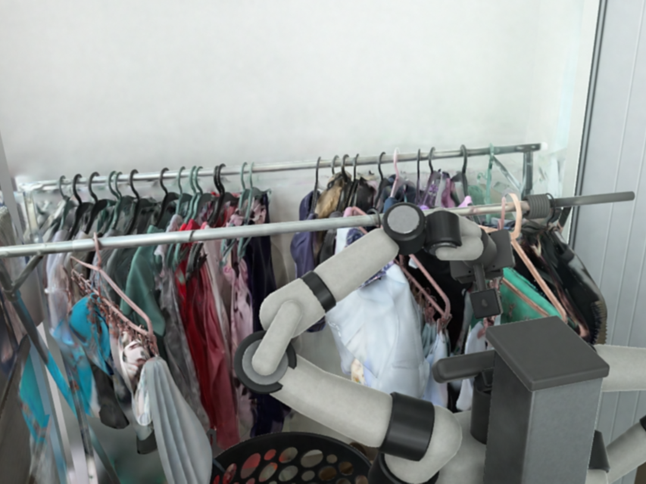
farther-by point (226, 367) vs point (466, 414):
2 feet
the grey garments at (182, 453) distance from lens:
5 feet
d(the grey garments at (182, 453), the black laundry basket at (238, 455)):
1 foot
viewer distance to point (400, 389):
5 feet
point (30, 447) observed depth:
7 feet
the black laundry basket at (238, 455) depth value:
6 feet
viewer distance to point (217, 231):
5 feet
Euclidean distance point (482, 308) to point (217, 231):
2 feet
